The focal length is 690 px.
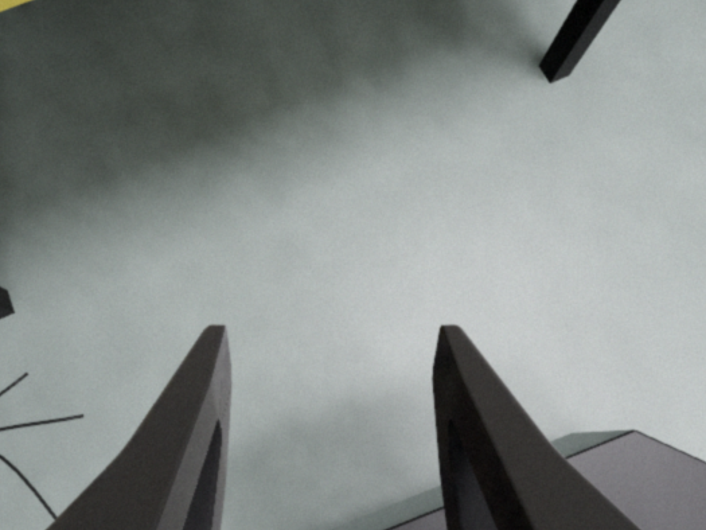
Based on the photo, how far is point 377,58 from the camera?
1.229m

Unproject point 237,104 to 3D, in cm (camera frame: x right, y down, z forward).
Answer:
(-20.4, -28.4, 119.3)

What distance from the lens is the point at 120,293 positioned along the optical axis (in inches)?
43.32

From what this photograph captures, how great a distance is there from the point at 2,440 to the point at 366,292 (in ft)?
1.964

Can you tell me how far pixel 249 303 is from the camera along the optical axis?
110.8 cm

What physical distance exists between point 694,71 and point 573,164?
297 mm

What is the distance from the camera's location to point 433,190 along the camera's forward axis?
46.14 inches

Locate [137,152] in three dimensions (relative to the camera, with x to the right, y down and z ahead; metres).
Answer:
(-0.370, -0.195, 1.161)

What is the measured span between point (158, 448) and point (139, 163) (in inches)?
45.02

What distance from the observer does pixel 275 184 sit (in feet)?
3.805

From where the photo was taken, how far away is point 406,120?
120.2 cm

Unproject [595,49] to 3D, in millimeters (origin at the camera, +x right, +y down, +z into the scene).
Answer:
(435, -393, 1255)

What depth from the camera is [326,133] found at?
1188 mm

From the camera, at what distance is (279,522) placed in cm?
103.1

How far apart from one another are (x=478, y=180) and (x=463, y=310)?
0.224m

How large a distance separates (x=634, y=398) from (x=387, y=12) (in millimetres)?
776

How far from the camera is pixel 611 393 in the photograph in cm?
110.4
